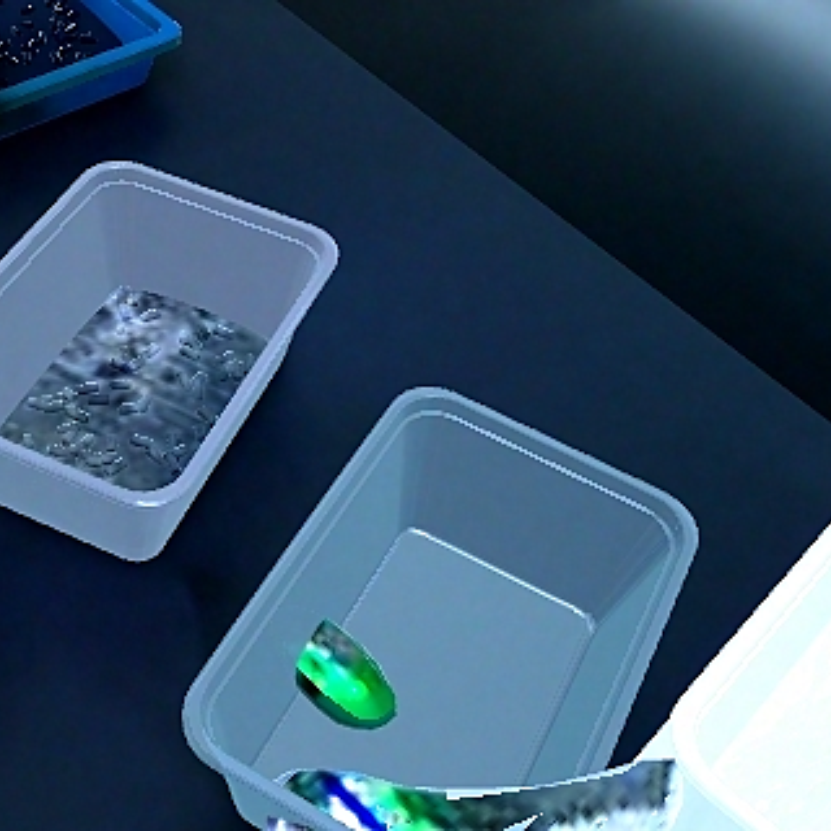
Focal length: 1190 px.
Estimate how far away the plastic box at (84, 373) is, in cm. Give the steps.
Actual span ≈ 16.2 cm
Opposite edges: (0, 505), (204, 187)
Span in the image = √((204 - 0)² + (505 - 187)²) = 378 px
Depth = focal length × actual span / span in the image = 1190 × 16.2 / 378 = 51.0 cm
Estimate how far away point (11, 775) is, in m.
0.399
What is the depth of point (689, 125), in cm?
68.4
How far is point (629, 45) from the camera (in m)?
0.737
